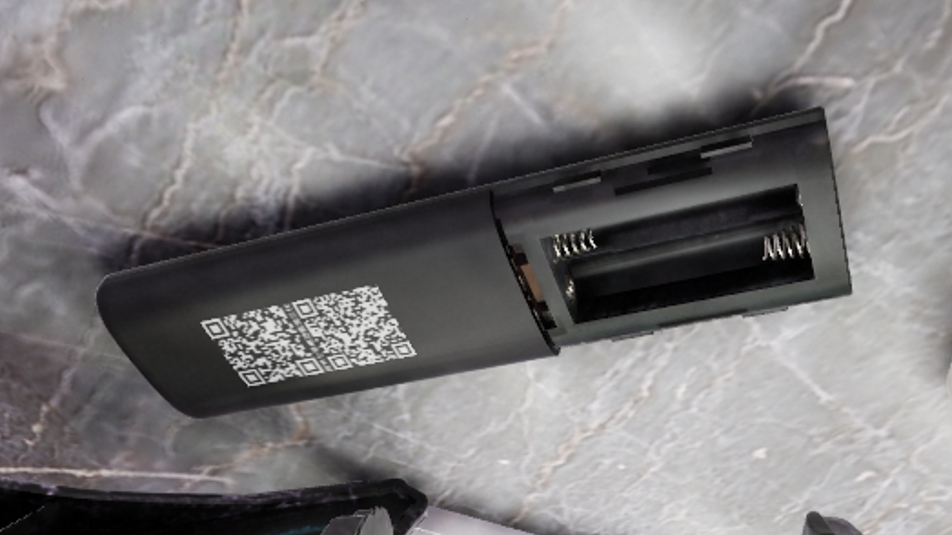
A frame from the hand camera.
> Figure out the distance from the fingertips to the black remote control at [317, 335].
Approximately 8.4 cm.
